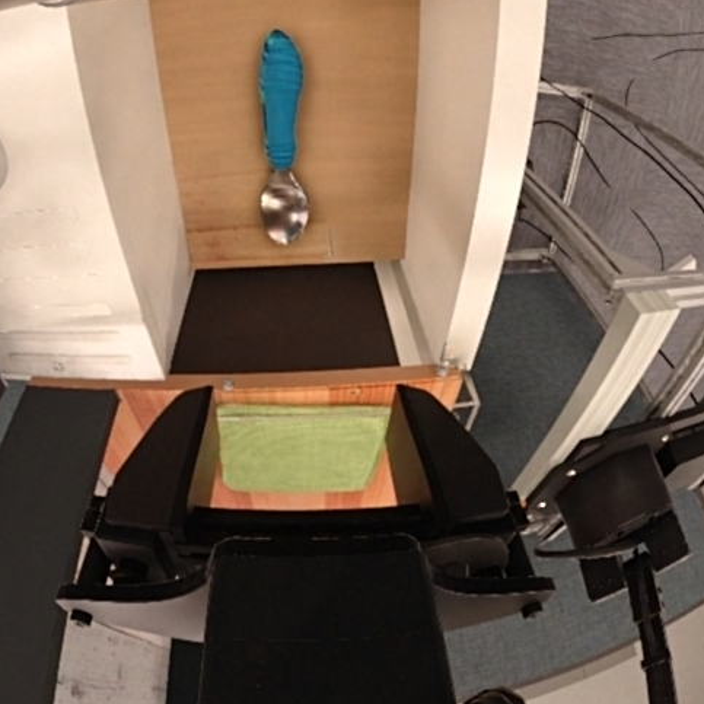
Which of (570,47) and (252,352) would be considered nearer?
(252,352)

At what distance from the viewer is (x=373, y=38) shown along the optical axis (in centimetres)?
21.0

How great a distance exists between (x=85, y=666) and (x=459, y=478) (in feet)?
1.021

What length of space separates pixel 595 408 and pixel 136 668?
0.441 metres

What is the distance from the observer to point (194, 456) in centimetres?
9.5

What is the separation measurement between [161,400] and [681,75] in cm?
124.9

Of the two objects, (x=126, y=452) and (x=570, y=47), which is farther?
(x=570, y=47)

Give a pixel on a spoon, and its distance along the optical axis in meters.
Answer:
(290,223), 0.287 meters

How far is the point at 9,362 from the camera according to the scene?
22.1 cm

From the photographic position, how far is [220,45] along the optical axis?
7.88 inches

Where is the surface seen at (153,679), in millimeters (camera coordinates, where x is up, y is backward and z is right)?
(-347, -333, -180)

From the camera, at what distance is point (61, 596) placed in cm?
6.5

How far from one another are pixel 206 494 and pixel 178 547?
0.023 m

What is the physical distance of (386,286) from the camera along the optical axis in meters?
0.313

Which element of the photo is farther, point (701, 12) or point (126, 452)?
point (701, 12)

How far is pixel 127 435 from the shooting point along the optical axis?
26.9 centimetres

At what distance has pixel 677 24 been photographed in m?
0.623

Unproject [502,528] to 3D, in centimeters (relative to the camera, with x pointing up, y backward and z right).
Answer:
(-3.8, -8.6, 3.2)
